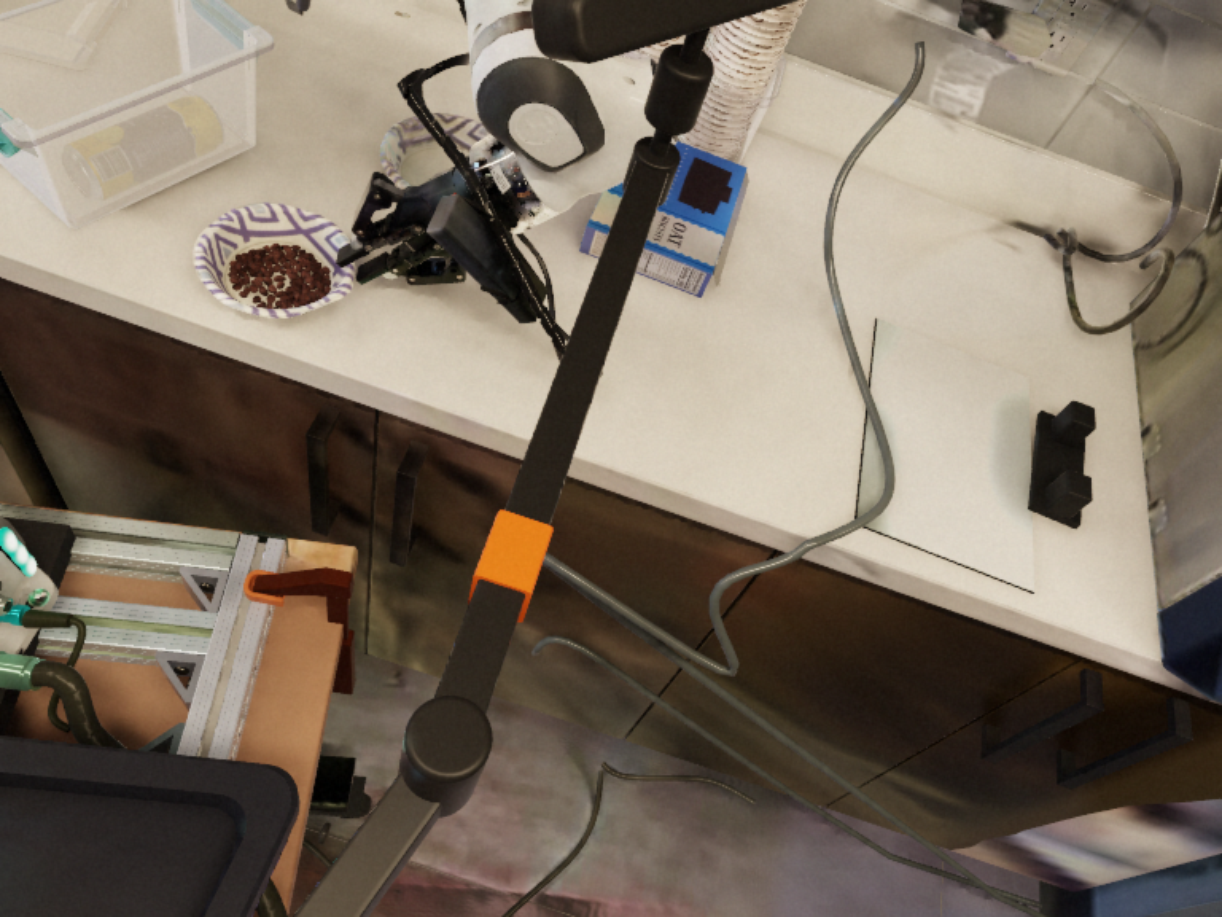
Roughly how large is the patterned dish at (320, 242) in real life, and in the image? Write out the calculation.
Real span ≈ 15.0 cm
Edges: (192, 250), (354, 270)
Apparent span = √((354 − 192)² + (270 − 250)²) = 163 px
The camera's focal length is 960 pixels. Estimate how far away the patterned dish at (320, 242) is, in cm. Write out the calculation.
Depth = focal length × real span ÷ apparent span = 960 × 15.0 ÷ 163 = 88.3 cm
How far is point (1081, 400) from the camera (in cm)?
113.2
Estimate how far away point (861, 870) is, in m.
1.648
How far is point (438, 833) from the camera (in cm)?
152.5
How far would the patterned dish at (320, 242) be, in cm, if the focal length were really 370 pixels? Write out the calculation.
Depth = focal length × real span ÷ apparent span = 370 × 15.0 ÷ 163 = 34.0 cm
